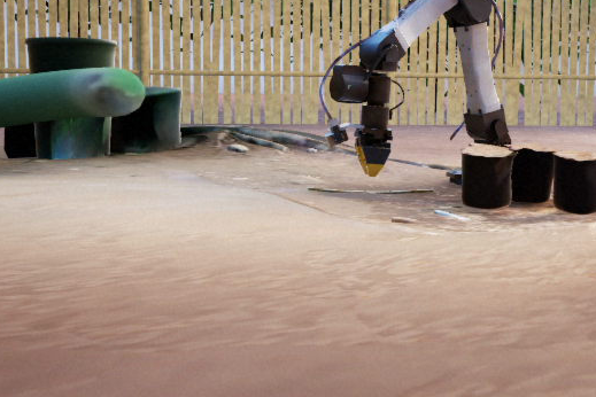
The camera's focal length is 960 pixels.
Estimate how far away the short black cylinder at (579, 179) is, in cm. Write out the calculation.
True size ≈ 11.2 cm
Edge pixels: (577, 214), (581, 151)
Size in the image = √((581 − 577)² + (214 − 151)²) = 63 px
Depth = focal length × true size ÷ size in the image = 960 × 11.2 ÷ 63 = 170.7 cm
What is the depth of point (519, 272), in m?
1.10
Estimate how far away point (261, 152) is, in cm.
234.8
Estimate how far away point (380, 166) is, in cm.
195.0
